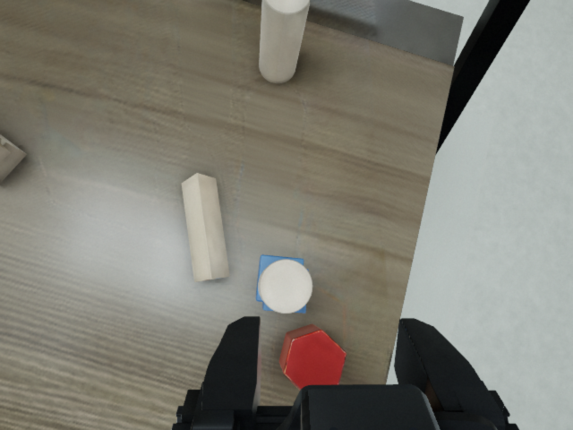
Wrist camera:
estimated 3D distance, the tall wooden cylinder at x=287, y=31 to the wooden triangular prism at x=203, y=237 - 0.147m
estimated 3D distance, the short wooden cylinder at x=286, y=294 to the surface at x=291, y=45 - 0.169m
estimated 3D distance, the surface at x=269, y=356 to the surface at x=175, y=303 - 0.079m
